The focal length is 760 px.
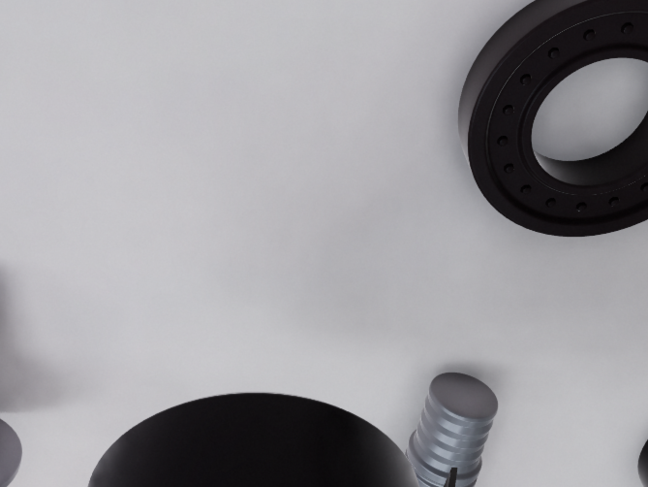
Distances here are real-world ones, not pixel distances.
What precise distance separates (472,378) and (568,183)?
5.1 centimetres

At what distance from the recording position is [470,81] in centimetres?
11.7

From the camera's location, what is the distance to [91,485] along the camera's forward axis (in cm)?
9.3

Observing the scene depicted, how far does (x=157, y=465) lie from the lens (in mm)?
84

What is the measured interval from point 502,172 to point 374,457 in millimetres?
53

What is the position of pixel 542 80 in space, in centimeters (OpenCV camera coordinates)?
(3.2, -2.4, 11.2)

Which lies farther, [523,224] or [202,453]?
[523,224]

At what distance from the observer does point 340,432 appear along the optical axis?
3.53 inches

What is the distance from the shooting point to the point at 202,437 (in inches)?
3.37

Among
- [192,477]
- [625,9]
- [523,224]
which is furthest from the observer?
[523,224]

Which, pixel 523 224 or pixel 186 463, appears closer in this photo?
pixel 186 463

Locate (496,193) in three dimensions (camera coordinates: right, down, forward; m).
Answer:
(0.027, -0.008, 0.122)

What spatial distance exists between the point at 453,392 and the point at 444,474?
1.6 cm

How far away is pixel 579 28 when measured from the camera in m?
0.11

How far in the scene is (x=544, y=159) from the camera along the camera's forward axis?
0.419ft

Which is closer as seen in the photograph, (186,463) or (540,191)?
(186,463)

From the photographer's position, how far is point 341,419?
0.301 feet

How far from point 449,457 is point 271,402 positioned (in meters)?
0.07

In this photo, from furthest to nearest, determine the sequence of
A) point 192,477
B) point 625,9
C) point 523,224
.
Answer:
point 523,224
point 625,9
point 192,477

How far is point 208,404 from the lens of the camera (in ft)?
0.29

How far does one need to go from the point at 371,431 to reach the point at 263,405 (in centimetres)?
1.4

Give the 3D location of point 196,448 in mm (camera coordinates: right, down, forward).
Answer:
(-14, 23, 84)

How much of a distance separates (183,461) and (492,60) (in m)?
0.07
